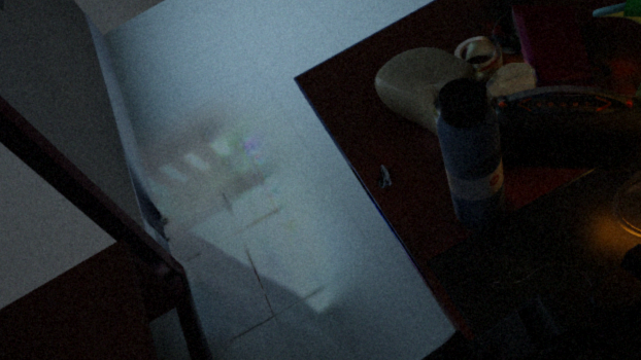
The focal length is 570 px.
What depth does the camera see the point at 469,255 at?
(A) 40.5 inches
(B) 22.2 inches
(A)
Which is closest to the camera between the black portable loudspeaker at 525,128 and the point at 51,313?
(A) the point at 51,313
(B) the black portable loudspeaker at 525,128
(B)
How long would a straight line from the black portable loudspeaker at 525,128 to the point at 427,179 be?
(A) 2.7 inches
(B) 8.6 inches
(C) 5.8 inches
(D) 3.9 inches
(B)
What's the z-distance of the point at 131,330 from the camera?
(A) 88.6 inches
(B) 63.2 inches
(B)
Depth reading at the point at 428,241?
(A) 77.6 inches
(B) 23.0 inches
(C) 142.5 inches
(D) 42.2 inches
(D)
what depth is the point at 606,150 at
(A) 27.2 inches
(B) 85.2 inches
(C) 58.2 inches
(D) 39.8 inches
(D)
what is distance of the point at 514,353 to the camera
(A) 49.6 inches
(B) 29.4 inches
(B)
